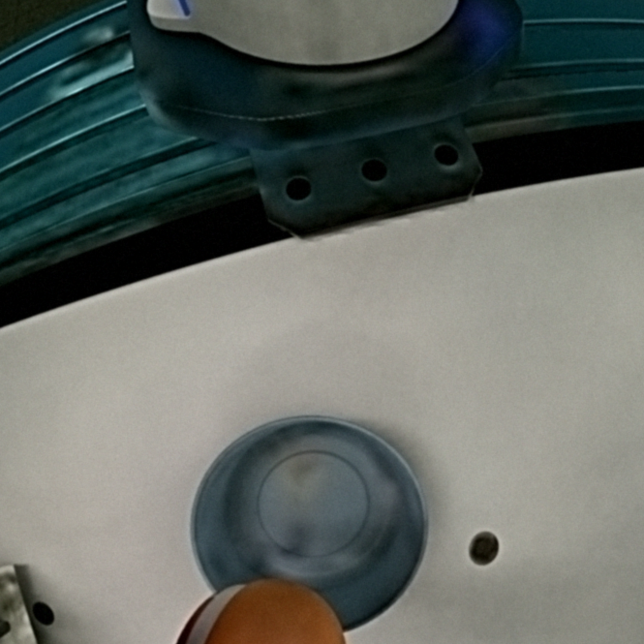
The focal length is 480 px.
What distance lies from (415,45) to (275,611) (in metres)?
0.226

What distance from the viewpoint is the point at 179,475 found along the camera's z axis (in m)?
0.263

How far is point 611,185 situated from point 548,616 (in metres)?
0.284

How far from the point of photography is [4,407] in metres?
0.275

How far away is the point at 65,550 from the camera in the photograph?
0.843ft

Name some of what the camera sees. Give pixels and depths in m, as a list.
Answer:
- blue-grey bowl (328, 519): 0.251 m

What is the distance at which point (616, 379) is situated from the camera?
262 millimetres

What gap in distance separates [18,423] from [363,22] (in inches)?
12.40

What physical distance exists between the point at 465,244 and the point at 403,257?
0.040 meters

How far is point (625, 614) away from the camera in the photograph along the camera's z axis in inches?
9.24

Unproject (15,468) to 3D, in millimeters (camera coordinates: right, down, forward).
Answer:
(-209, 100, 268)

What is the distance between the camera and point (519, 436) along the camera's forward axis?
0.851 ft

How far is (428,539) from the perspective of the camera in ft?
0.826

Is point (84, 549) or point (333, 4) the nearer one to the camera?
point (333, 4)

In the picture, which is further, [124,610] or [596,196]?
[596,196]

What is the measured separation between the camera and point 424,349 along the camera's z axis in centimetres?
27.0

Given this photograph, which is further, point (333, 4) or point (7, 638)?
point (7, 638)

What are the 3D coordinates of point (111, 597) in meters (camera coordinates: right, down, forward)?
(-0.132, 0.179, 0.251)
